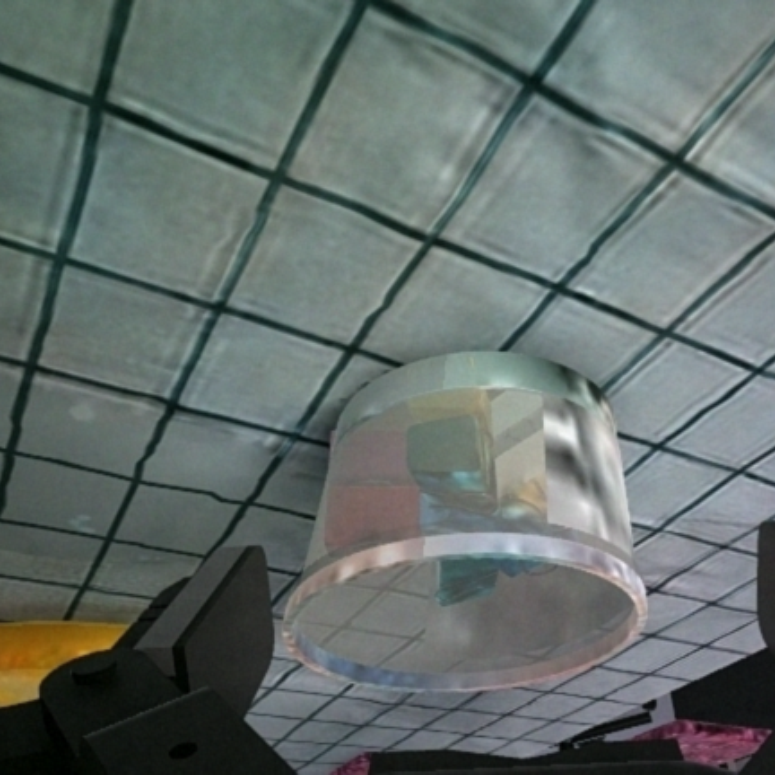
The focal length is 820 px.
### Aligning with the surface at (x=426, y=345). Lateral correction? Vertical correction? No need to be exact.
Correction is 2 cm to the left and 3 cm up.

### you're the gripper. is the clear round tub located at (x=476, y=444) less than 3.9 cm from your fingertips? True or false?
false

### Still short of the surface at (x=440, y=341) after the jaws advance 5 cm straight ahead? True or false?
true

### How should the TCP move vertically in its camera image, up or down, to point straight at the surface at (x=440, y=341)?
Up, toward the surface at (x=440, y=341).

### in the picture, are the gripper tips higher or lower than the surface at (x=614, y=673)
The gripper tips are higher in the picture.

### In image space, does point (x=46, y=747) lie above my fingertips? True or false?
False.

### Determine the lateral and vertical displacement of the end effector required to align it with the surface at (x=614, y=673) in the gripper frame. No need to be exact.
7 cm to the right and 19 cm down to line up with the surface at (x=614, y=673).

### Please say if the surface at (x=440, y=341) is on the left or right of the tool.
I'm going with left.

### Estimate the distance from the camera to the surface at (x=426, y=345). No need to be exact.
Roughly 24 cm from the viewpoint.

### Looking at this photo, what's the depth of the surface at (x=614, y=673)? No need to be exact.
The depth is 48 cm.

